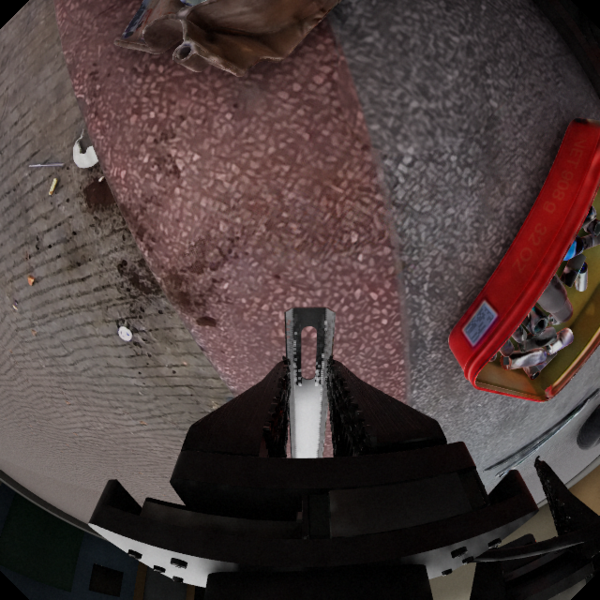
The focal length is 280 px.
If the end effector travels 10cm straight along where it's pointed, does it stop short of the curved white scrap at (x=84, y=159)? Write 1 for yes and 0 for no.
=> 1
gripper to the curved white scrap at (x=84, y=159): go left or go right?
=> left
